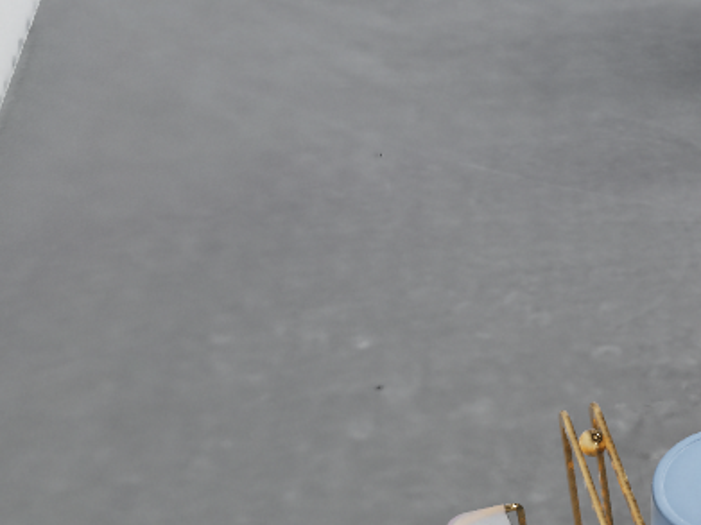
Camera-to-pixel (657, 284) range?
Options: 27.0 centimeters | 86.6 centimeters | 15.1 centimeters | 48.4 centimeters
86.6 centimeters
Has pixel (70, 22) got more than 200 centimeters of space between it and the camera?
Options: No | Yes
No
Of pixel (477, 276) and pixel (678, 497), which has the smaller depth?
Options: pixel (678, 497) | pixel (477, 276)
pixel (678, 497)
